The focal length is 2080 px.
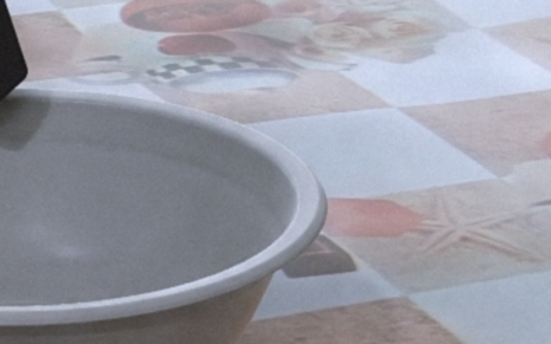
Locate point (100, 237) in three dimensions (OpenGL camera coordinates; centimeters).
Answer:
(-4.3, -1.6, -51.0)

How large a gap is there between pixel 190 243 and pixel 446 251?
83mm

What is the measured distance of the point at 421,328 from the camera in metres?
0.505

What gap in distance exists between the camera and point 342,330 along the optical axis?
1.647 feet

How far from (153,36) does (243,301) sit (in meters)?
0.295

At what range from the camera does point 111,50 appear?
2.301 ft

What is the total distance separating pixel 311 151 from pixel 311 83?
0.206 feet

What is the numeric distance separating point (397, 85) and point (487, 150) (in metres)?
0.064

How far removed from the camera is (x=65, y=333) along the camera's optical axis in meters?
0.403

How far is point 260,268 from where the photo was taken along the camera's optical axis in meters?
0.418

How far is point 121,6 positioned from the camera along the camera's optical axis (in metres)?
0.741

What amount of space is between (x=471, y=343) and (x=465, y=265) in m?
0.046

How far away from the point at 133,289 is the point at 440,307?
0.253 ft

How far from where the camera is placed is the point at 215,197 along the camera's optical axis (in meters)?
0.495

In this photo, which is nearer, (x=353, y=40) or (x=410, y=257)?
(x=410, y=257)

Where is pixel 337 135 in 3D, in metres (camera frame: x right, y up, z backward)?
(0.019, 0.011, -0.630)

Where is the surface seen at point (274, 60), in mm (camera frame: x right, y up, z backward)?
(0, 37, -699)

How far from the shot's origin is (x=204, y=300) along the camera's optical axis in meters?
0.406

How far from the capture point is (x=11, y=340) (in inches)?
15.81
